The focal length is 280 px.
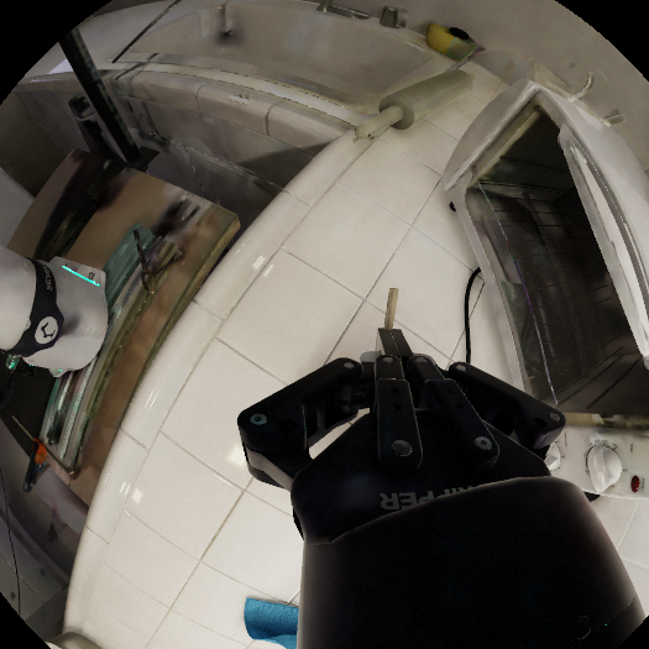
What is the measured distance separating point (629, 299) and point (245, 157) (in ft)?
1.975

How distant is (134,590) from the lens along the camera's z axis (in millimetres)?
181

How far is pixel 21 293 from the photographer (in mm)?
175

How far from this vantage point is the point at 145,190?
43.1cm

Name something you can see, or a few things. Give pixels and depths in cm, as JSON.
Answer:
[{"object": "white toaster oven", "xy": [548, 169], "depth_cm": 15.4}, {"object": "rolling pin", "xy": [406, 113], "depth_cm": 30.6}]

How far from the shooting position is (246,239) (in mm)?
280

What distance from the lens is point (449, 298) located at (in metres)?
0.294

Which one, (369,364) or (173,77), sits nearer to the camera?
(369,364)

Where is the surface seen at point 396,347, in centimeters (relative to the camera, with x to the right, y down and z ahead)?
(3.6, 1.2, 13.9)

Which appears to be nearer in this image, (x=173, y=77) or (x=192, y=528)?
(x=192, y=528)

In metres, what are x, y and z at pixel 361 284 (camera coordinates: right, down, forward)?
(0.037, -0.040, 0.286)

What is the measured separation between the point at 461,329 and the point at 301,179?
24.9 cm

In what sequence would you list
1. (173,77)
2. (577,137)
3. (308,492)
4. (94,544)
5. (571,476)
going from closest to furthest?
(308,492) < (577,137) < (571,476) < (94,544) < (173,77)

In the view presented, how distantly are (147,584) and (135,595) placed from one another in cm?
4.0

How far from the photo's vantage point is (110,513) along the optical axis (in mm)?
205

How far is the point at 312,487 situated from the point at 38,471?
1.863 ft

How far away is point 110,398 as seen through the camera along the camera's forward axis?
0.359m

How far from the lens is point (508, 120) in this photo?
0.561ft
